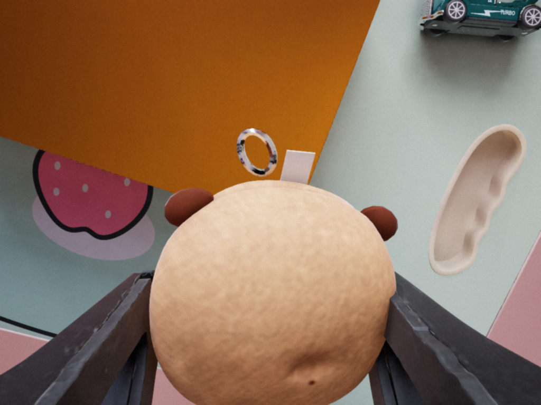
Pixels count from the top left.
### The spot at [492, 27] nearer to the lens than the brown plush toy @ [225, 330]?
No

### camera to the spot at [412, 306] distance pls
I need it in inches. Just the number.
2.9

### What's the camera depth reading for the spot at [242, 73], in inches? Just the number.
7.5

### Depth reading at the spot at [131, 261], in inches? Just the number.
11.5

### Given 5 inches, is the spot at [57, 213] nearer the camera than that?
No

